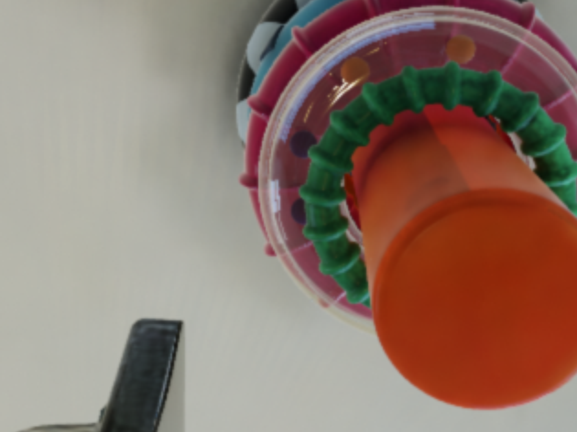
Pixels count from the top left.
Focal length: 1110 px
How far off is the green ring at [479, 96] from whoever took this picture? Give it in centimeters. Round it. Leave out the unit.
24

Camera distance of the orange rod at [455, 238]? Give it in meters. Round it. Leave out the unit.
0.19

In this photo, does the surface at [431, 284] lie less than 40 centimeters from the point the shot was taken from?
Yes.

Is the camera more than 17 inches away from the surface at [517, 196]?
No.

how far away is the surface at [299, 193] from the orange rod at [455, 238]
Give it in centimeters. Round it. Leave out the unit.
7

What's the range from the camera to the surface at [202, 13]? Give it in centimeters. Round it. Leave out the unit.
37

